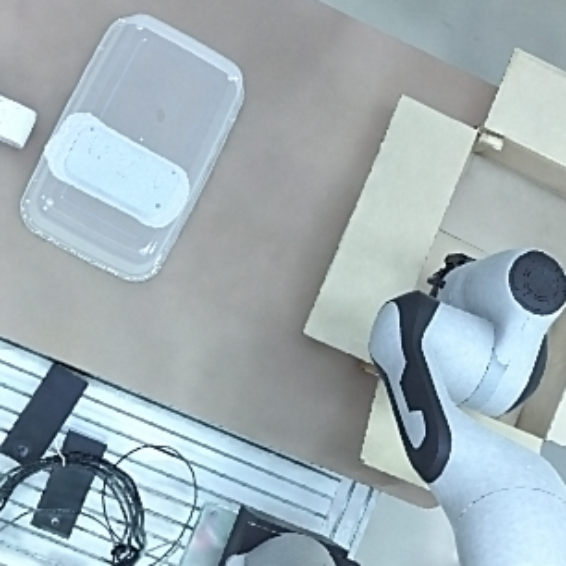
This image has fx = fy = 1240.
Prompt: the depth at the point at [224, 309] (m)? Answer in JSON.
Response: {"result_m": 1.71}

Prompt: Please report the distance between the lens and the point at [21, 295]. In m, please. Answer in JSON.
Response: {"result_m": 1.65}

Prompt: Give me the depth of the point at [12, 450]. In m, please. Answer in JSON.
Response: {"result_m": 1.77}

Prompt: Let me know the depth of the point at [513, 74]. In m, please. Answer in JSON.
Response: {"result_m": 1.70}

